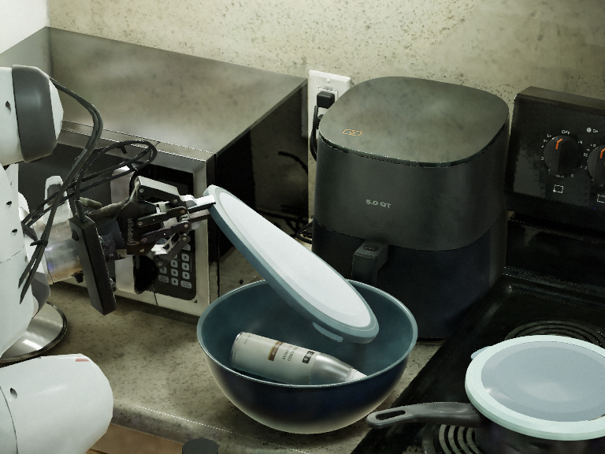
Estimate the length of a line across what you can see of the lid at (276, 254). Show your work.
True size ≈ 29.4 cm
Opposite edges: (206, 189), (370, 341)
Apparent size = √((370 − 206)² + (341 − 189)²) = 224 px
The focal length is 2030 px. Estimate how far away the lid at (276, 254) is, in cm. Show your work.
Distance = focal length × true size / apparent size = 2030 × 29.4 / 224 = 266.4 cm
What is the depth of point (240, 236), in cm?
259.1
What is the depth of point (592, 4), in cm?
288.9
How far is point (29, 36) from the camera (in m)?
3.240
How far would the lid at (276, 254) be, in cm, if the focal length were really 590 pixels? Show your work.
Distance = focal length × true size / apparent size = 590 × 29.4 / 224 = 77.4 cm
